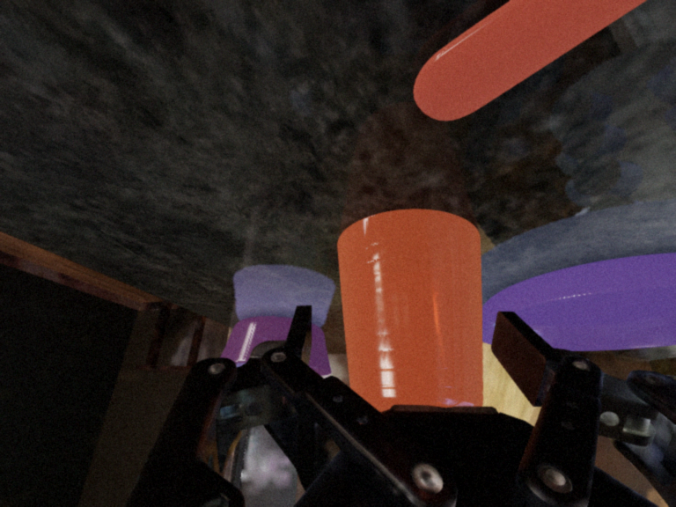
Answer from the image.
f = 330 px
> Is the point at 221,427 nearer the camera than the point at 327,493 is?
nope
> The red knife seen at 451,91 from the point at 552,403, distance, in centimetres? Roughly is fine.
about 9 centimeters
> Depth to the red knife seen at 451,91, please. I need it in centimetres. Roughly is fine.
about 9 centimeters
